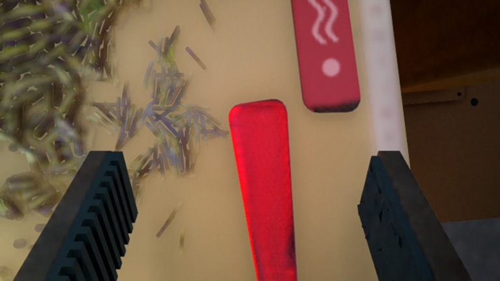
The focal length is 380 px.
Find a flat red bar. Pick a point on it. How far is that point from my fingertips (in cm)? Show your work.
Where the fingertips would meet: pixel (245, 184), depth ≈ 10.9 cm
Flat red bar: pixel (330, 47), depth ≈ 13.8 cm
Ahead = object depth − fingertip depth = 13.8 − 10.9 = 2.9 cm
Right of the fingertips ≈ 3.1 cm
Down from the fingertips ≈ -4.7 cm
Straight-line distance = √(ahead² + right² + down²) = √(2.9² + 3.1² + (-4.7)²) = 6.3 cm
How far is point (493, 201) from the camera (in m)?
0.60
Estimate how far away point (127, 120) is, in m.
0.15
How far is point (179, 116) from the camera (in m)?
0.15
